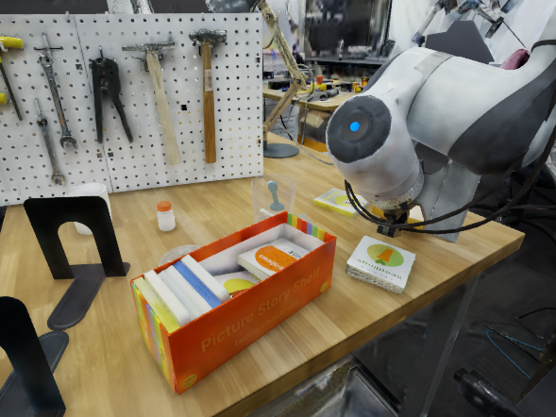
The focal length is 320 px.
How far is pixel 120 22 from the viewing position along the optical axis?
641mm

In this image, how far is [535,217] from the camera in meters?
1.983

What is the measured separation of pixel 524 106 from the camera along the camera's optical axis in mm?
293

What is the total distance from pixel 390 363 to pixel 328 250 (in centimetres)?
100.2

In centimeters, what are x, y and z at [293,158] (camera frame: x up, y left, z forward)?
(16.9, -4.5, 104.9)

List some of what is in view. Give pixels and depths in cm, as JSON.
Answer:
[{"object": "desk lamp", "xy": [224, 6], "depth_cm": 86.6}, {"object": "black bookend", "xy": [32, 398], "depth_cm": 31.5}, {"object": "red box", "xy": [269, 303], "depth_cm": 40.8}, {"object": "black pliers", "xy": [105, 77], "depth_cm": 65.4}]

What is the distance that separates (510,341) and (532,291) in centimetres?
40.7

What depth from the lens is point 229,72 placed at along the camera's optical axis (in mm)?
752

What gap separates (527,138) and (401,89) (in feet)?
0.381

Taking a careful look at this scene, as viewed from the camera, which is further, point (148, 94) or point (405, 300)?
point (148, 94)

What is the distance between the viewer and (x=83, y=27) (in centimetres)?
61.1

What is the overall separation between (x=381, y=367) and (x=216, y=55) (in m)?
1.196

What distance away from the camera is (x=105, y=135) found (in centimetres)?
71.8

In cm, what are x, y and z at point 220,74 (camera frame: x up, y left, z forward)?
(32.9, 14.2, 74.7)

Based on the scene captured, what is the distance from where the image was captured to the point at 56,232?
1.491 ft

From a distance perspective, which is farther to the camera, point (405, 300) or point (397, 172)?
point (405, 300)

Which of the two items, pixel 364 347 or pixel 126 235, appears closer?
pixel 126 235

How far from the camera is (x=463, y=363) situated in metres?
1.275
